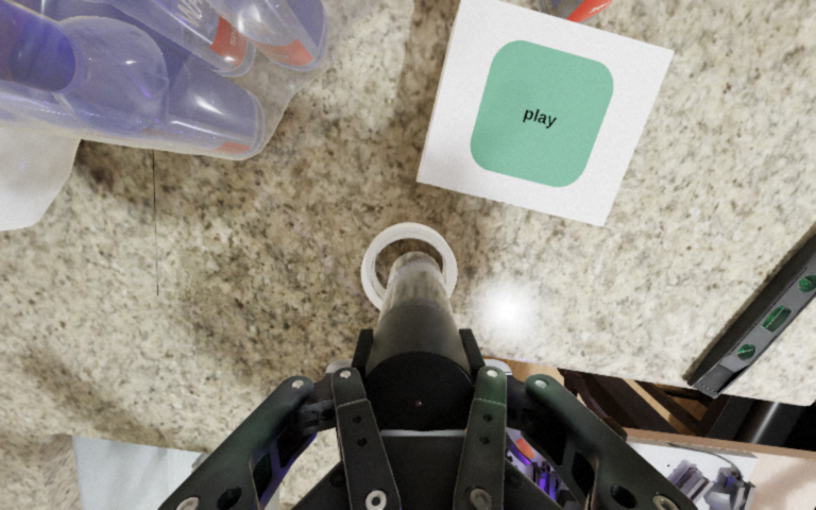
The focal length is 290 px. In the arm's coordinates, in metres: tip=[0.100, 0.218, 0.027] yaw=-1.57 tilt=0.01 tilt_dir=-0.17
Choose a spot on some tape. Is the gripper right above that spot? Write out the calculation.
Tape: pixel (451, 270)
Where the gripper would land: (412, 279)
Error right in the picture: about 0.039 m
Error up in the picture: about 0.008 m
Picture right, in the arm's axes = (cos(yaw), sin(yaw)) = (cos(-1.57), sin(-1.57)) = (0.001, -1.000)
Picture up, in the arm's axes = (-sin(yaw), cos(yaw)) = (1.000, 0.001)
Move = error right * picture right + error up * picture up = 0.039 * (0.001, -1.000) + 0.008 * (1.000, 0.001) = (0.008, -0.039) m
Target = tip + move = (0.100, 0.218) + (0.008, -0.039) = (0.108, 0.179) m
Distance to move = sqrt(0.008^2 + (-0.039)^2) = 0.040 m
Lined up (within 0.02 m)? 0.040 >= 0.02, so no
